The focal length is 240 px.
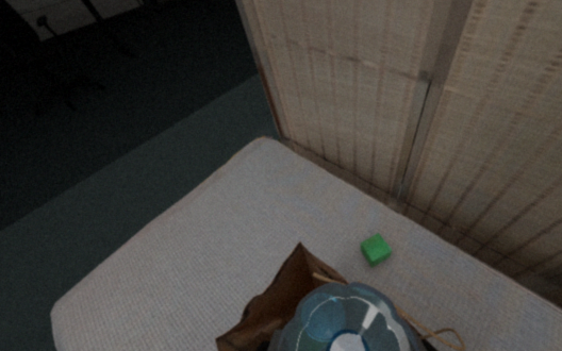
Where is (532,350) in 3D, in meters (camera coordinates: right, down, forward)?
(0.485, 0.342, 0.389)

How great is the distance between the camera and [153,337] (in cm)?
61.3

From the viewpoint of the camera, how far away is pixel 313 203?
2.320 ft

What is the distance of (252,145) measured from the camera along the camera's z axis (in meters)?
0.924

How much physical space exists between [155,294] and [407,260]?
617 millimetres

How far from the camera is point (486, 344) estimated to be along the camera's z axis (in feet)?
1.367

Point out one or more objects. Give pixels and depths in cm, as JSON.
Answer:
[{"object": "green block", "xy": [368, 249], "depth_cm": 54.0}]

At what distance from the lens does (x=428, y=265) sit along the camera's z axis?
0.525 meters

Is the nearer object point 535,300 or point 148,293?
point 535,300

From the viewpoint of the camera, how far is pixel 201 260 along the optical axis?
695mm

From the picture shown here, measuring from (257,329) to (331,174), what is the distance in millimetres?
475

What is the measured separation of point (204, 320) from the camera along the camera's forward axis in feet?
1.975

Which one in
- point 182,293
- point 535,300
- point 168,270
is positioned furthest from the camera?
point 168,270

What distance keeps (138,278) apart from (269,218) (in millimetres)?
352

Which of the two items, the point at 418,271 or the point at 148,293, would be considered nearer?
the point at 418,271

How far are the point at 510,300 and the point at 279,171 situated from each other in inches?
26.45

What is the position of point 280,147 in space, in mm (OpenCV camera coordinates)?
(14, -95, 882)

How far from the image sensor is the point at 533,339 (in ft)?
1.298
